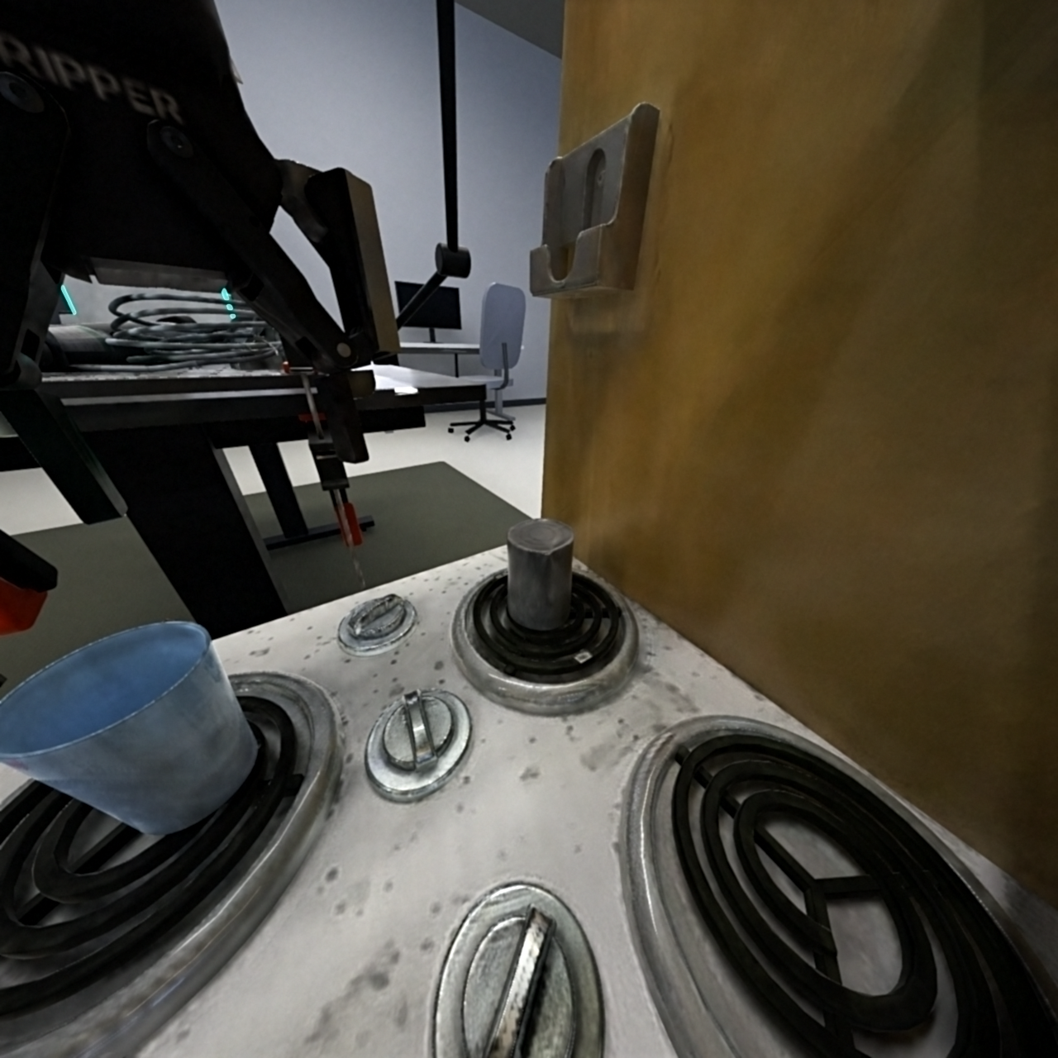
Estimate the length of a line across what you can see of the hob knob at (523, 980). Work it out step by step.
Physical span ~ 3.3 cm
Endpoints: (463, 980), (572, 980)
Span in the image = 572 - 463 = 109 px
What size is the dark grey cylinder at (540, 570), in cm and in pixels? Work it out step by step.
Physical span ~ 7.3 cm
Endpoints: (540, 518), (540, 630)
Span in the image = 630 - 518 = 112 px
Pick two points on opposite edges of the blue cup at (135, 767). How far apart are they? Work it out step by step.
Physical span ~ 7.4 cm
Endpoints: (82, 647), (165, 834)
Span in the image = sqrt((165 - 82)**2 + (834 - 647)**2) = 205 px
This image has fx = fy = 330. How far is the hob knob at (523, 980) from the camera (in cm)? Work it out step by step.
Distance = focal length * physical span / span in the image = 330 * 3.3 / 109 = 10.0 cm
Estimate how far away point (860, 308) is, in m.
0.13
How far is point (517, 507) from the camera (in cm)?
170.9
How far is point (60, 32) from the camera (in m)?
0.08
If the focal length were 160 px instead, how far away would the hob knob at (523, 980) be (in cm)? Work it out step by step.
Distance = focal length * physical span / span in the image = 160 * 3.3 / 109 = 4.8 cm
